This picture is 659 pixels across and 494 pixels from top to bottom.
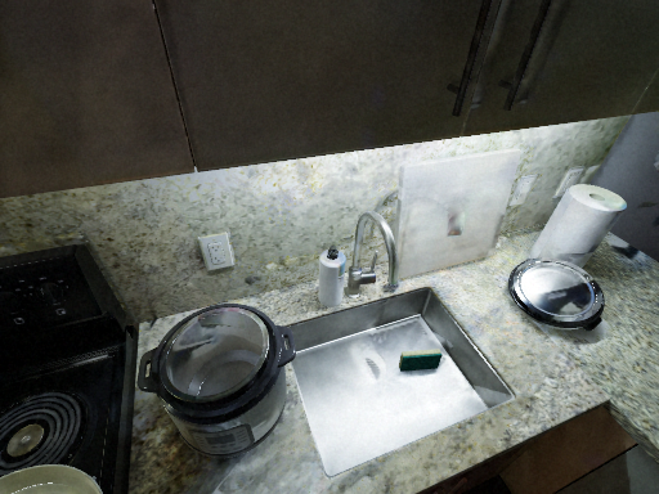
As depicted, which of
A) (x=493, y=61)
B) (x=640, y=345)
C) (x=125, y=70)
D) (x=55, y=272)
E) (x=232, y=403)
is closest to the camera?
(x=125, y=70)

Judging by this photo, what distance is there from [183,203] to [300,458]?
2.024 feet

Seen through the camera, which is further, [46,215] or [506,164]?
[506,164]

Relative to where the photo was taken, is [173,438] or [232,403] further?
[173,438]

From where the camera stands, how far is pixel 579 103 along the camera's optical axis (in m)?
0.604

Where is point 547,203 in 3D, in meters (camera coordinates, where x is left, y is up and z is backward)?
(-0.856, 0.169, -1.304)

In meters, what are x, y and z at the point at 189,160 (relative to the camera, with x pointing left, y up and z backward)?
(0.177, 0.110, -0.422)

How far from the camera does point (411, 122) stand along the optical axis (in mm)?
503

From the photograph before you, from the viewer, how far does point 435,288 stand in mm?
1084

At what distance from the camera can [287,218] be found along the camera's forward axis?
90.2 cm

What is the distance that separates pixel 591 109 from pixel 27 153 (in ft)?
2.870

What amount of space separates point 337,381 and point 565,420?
1.854ft

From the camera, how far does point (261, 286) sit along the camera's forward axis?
103.0cm

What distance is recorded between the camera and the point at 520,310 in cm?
100.0

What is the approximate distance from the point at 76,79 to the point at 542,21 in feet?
1.827

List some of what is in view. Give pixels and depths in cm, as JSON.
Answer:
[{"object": "lid", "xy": [568, 287], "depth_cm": 101.5}, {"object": "white soap bottle", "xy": [335, 282], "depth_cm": 93.5}, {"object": "paper towel roll", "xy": [572, 245], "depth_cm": 105.9}, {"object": "burner knob", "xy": [49, 290], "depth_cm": 66.2}, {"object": "green sponge", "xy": [424, 363], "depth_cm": 99.1}, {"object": "cooking pot", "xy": [220, 341], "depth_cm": 78.9}]

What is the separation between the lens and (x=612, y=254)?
1250 mm

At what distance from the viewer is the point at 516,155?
40.12 inches
